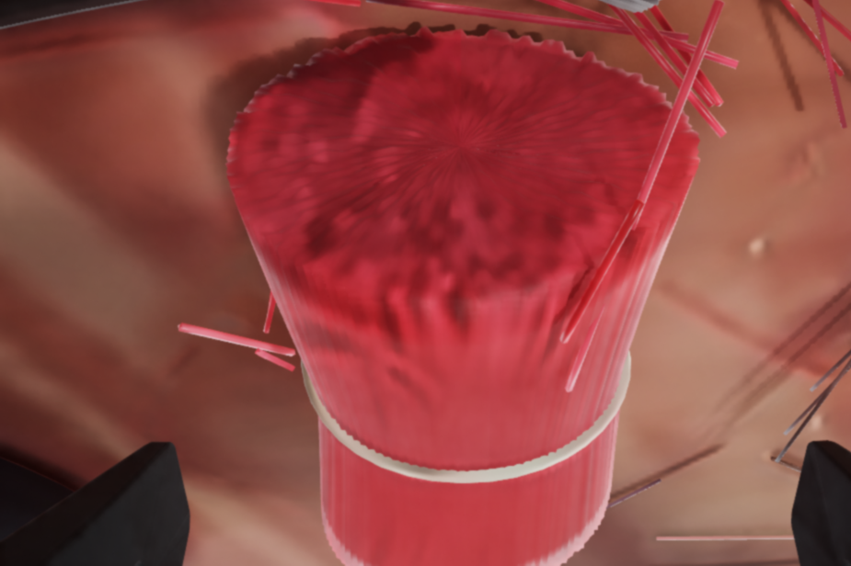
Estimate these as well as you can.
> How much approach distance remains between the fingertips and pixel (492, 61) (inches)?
1.2 inches
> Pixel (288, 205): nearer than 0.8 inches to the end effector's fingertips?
No
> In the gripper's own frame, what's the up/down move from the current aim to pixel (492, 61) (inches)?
Up: 1.8 inches
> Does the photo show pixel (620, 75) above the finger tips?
Yes
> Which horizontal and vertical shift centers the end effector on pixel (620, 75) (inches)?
Right: 0.7 inches / up: 1.7 inches
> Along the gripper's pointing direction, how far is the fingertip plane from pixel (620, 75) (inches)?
1.1 inches
